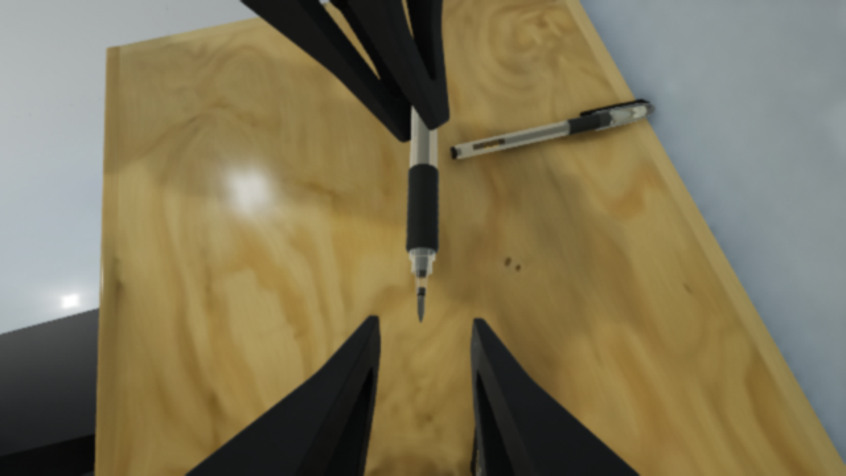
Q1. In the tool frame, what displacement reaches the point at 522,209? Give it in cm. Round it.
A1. Right 6 cm, down 2 cm, forward 13 cm.

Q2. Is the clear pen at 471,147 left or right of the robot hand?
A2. Right.

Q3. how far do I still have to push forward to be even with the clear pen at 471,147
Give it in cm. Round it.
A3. Approximately 16 cm.

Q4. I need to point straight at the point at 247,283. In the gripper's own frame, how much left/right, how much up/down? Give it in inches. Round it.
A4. Left 5 in, down 2 in.

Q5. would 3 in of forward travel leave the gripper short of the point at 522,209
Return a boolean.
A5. True

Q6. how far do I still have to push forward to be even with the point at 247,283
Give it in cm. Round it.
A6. Approximately 9 cm.

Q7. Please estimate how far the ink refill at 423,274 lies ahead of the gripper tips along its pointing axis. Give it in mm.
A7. Approximately 9 mm.

